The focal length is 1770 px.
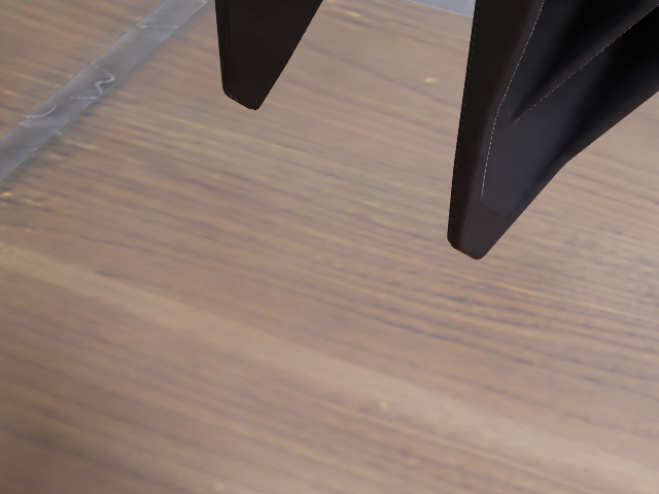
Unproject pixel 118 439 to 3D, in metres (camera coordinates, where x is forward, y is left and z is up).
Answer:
(0.510, 0.061, -0.056)

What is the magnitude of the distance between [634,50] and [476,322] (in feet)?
0.642

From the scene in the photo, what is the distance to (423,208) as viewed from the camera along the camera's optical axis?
1.985 feet

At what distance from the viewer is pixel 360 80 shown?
0.670 m

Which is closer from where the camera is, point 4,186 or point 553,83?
point 553,83

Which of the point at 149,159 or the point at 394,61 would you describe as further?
the point at 394,61

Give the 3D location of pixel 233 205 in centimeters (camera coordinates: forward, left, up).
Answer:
(60.3, 3.3, 1.4)

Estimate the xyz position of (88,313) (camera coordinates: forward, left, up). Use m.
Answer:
(0.555, 0.076, -0.021)

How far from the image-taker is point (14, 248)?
581mm

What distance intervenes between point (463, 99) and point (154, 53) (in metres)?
0.344

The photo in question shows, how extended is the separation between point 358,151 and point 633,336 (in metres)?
0.131

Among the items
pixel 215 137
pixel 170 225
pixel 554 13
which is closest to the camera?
pixel 554 13

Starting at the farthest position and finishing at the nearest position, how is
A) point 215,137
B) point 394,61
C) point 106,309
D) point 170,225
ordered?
point 394,61 > point 215,137 > point 170,225 > point 106,309

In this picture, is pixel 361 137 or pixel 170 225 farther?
pixel 361 137

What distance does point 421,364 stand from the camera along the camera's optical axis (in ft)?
1.771

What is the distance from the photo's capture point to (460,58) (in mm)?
685

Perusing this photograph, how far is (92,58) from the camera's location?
67.8cm

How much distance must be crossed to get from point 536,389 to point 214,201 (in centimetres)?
13.8

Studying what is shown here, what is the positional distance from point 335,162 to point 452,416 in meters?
0.136

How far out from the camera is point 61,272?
0.572 meters

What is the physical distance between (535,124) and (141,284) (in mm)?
229

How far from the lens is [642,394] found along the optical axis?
1.744 feet

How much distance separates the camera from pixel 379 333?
55.1 cm
